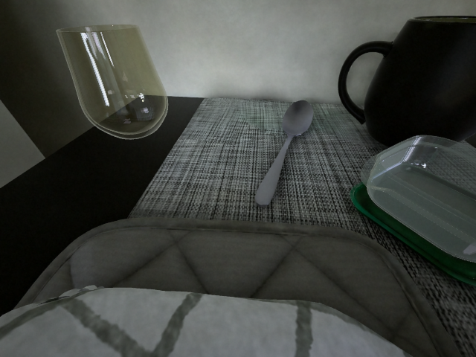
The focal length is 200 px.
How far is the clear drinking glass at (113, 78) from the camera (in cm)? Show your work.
True size ≈ 8.0 cm
Edges: (76, 91), (154, 65)
Apparent size = √((154 - 76)² + (91 - 65)²) = 82 px
Distance from the camera = focal length · true size / apparent size = 200 · 8.0 / 82 = 19.5 cm
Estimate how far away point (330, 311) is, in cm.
7.3
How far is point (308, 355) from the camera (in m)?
0.06
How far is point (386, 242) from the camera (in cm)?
13.8
